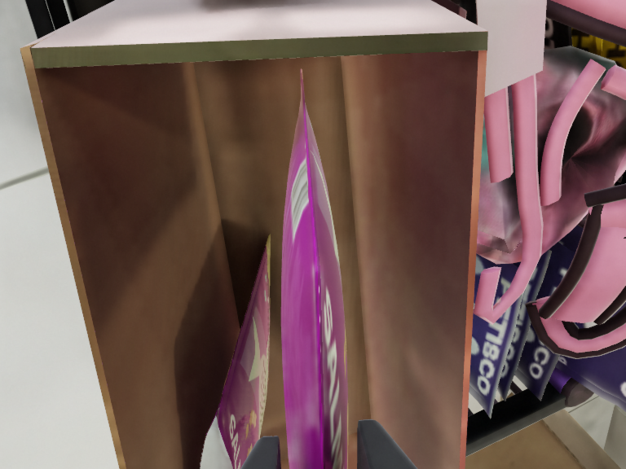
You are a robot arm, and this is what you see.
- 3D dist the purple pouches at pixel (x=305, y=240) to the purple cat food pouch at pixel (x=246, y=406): 18 centimetres
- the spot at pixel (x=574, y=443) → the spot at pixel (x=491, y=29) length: 152 centimetres
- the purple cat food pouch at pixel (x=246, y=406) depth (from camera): 27 centimetres
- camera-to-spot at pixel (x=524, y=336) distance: 42 centimetres
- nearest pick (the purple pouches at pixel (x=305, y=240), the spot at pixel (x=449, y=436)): The purple pouches at pixel (x=305, y=240)
